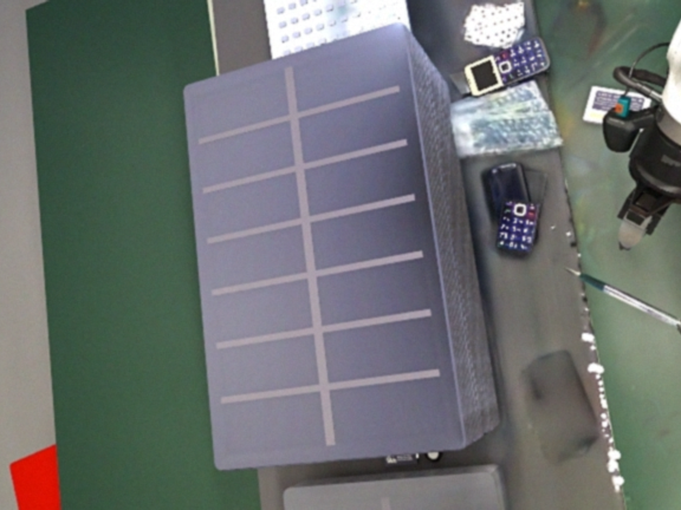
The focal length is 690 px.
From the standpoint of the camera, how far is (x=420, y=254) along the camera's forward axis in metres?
0.809

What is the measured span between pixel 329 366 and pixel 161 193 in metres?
0.585

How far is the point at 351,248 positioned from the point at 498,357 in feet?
0.952

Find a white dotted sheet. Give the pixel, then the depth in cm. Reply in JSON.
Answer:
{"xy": [497, 36], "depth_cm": 102.4}

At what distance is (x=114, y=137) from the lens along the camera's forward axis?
4.350ft

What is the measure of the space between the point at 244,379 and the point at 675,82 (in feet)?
1.957

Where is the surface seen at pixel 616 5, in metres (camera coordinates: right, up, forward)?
(0.406, 0.368, 0.991)

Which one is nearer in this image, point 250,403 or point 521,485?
point 250,403

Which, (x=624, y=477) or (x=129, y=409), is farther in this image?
(x=129, y=409)

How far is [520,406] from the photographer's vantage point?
3.121 feet

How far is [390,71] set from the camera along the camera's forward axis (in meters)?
0.854

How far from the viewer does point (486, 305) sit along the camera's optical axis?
98.7cm

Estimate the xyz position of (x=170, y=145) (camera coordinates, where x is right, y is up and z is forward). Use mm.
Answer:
(-307, 199, 1273)

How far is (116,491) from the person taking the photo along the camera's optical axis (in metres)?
1.227

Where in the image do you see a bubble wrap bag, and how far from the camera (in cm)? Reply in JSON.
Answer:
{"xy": [521, 118], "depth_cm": 97.6}

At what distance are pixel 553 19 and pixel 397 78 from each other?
337 millimetres

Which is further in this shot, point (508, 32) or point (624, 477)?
point (508, 32)

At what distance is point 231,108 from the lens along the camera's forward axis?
940 millimetres

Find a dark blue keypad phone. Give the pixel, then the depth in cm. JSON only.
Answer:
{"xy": [514, 226], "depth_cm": 96.8}

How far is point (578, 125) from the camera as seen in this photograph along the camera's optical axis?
0.991 meters
